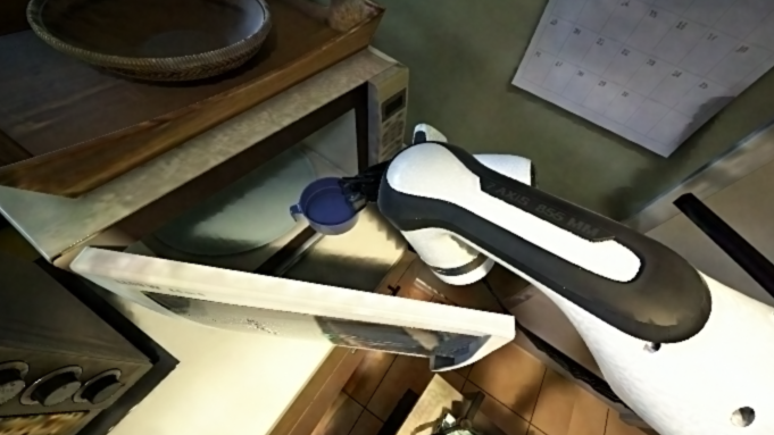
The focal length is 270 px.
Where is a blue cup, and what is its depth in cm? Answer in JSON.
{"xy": [330, 199], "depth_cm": 51.9}
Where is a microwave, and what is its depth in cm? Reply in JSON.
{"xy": [219, 217], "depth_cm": 53.7}
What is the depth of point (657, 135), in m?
0.46
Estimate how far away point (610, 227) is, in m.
0.17
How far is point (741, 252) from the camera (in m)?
0.35
